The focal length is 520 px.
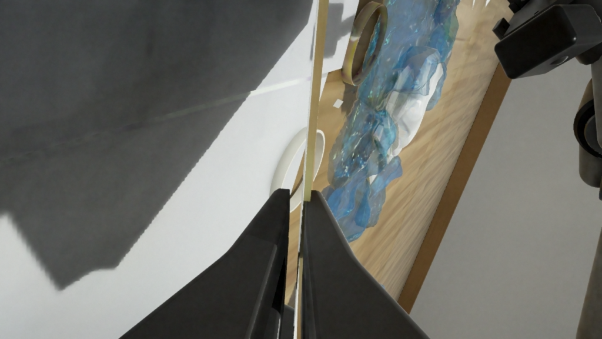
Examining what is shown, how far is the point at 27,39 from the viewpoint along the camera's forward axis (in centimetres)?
17.4

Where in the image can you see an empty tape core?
(348, 67)

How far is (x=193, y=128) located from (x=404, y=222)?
1.25 meters

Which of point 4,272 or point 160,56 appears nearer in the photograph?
point 4,272

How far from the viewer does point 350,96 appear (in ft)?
1.76

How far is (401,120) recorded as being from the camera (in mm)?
631

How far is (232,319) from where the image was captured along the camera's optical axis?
0.06m

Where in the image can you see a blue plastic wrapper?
(347,160)

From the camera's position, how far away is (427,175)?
152.1 centimetres

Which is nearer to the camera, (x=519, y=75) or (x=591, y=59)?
(x=519, y=75)

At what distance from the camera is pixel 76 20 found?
0.19m

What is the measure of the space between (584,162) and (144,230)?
330 millimetres

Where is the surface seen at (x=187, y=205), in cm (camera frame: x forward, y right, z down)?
(31.9, -7.0, 2.2)

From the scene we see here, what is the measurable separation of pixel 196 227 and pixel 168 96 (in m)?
0.11

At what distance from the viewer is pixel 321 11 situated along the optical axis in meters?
0.07

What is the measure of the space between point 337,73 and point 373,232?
616mm

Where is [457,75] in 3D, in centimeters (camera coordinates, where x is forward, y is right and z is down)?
(122.0, 36.9, -22.2)

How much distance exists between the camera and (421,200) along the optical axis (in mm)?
1654

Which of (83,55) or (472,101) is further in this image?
(472,101)

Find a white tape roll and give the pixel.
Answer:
(284, 168)
